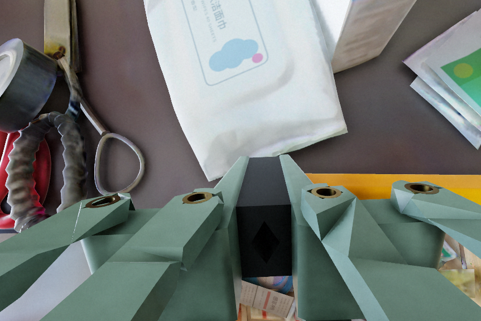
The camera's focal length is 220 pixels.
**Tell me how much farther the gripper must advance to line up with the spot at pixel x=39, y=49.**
0.121 m.

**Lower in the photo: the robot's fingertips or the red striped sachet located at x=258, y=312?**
The red striped sachet located at x=258, y=312.

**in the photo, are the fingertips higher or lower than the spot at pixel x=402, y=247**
Higher.

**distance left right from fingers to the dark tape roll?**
0.158 m left.

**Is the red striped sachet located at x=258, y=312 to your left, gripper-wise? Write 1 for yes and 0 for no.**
1

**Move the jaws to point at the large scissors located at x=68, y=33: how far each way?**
0.161 m left and 0.088 m up.

